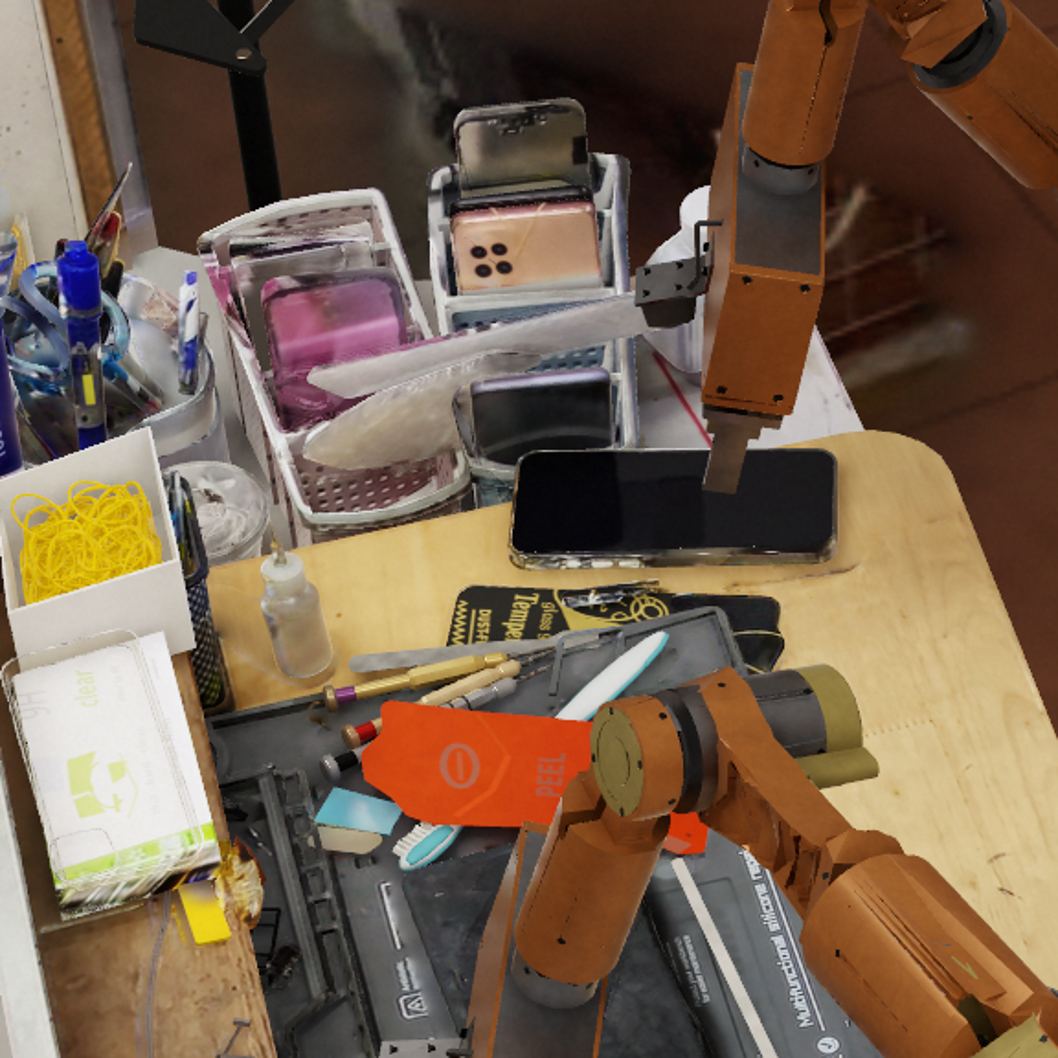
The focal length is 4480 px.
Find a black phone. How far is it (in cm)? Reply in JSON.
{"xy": [577, 533], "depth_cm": 226.0}
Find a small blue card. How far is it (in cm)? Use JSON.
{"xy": [340, 812], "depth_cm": 213.2}
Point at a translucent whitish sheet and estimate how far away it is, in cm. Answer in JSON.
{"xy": [405, 390], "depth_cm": 226.9}
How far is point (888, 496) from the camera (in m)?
2.284
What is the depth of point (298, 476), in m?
2.312
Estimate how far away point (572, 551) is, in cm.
225.1
